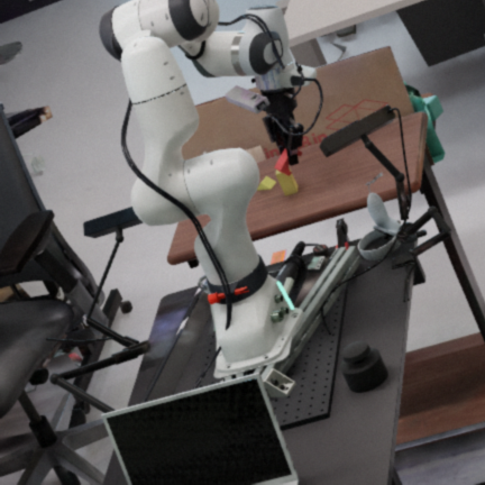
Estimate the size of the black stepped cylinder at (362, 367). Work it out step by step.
True span ≈ 9.7 cm
Endpoints: (351, 342), (373, 389)
Apparent span = √((373 - 351)² + (389 - 342)²) = 52 px
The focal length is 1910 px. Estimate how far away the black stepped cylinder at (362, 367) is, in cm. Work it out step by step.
Depth = focal length · true span / apparent span = 1910 · 9.7 / 52 = 356.3 cm
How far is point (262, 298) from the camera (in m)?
3.720
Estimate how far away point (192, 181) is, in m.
3.618
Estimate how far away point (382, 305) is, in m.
3.816
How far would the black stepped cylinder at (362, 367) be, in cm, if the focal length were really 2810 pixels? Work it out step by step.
Depth = focal length · true span / apparent span = 2810 · 9.7 / 52 = 524.2 cm
